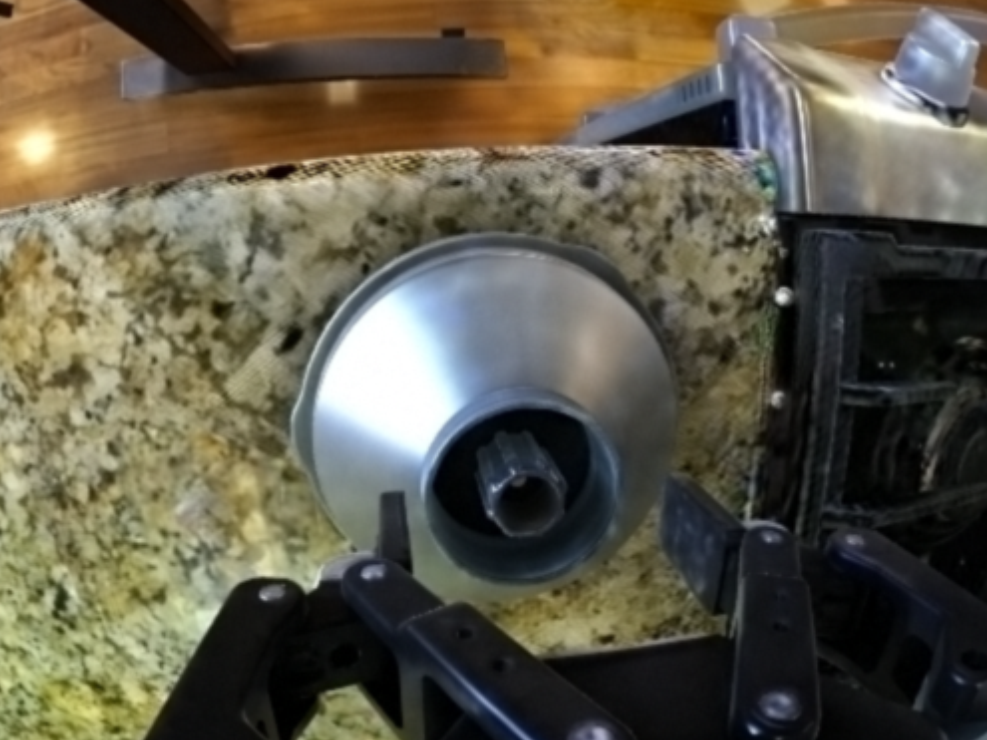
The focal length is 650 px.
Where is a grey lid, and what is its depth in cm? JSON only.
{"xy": [475, 360], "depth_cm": 17.9}
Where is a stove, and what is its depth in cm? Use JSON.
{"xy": [814, 375], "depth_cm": 23.4}
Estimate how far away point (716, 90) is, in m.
0.275
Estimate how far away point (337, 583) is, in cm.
12.0
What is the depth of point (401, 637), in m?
0.093
